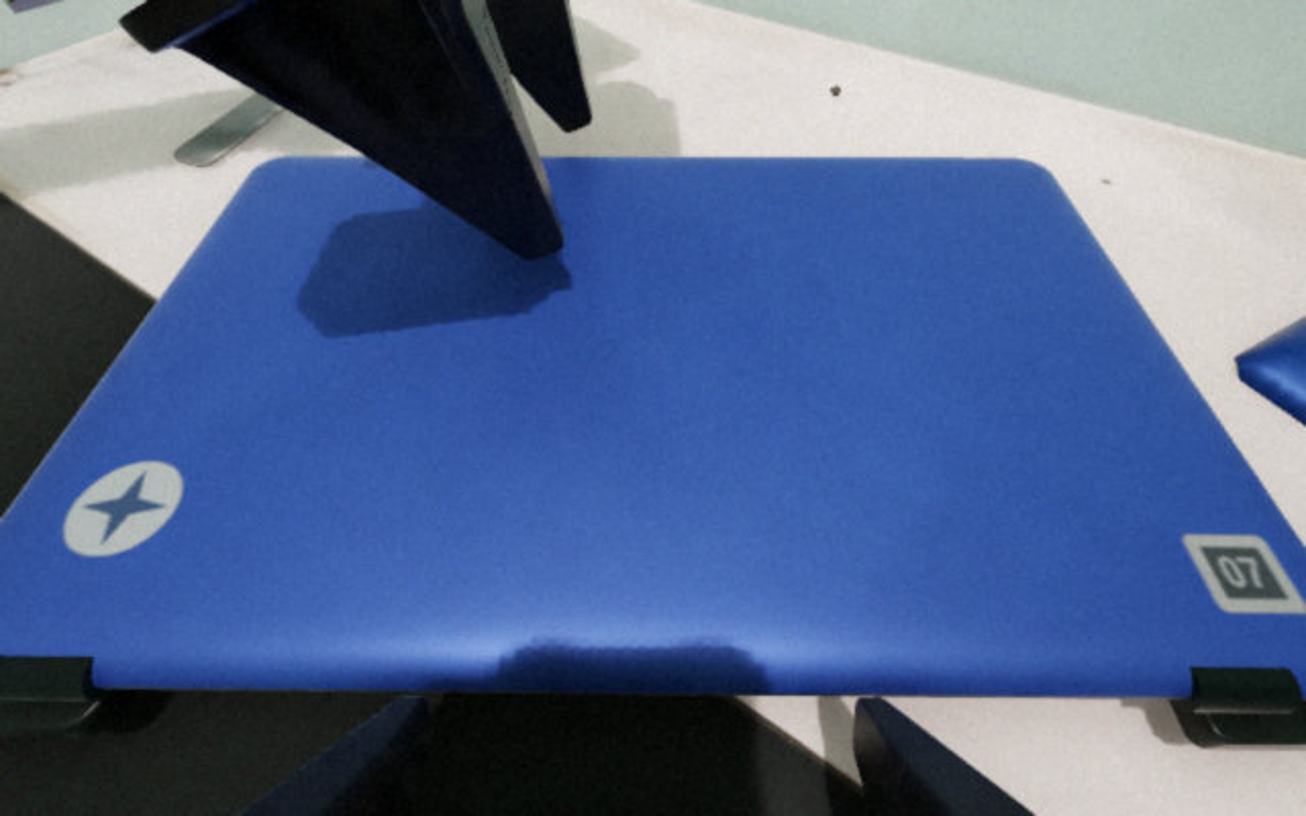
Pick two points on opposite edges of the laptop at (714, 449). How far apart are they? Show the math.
Real span ≈ 25.8 cm
Edge pixels: (55, 442), (1242, 455)
Span in pixels = √((1242 − 55)² + (455 − 442)²) = 1187 px
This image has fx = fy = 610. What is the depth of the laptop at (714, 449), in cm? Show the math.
Depth = focal length × real span / span in pixels = 610 × 25.8 / 1187 = 13.3 cm
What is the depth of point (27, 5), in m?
0.08
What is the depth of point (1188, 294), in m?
0.20
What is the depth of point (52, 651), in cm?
10.8
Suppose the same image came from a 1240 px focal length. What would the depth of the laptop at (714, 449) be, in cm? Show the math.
Depth = focal length × real span / span in pixels = 1240 × 25.8 / 1187 = 27.0 cm
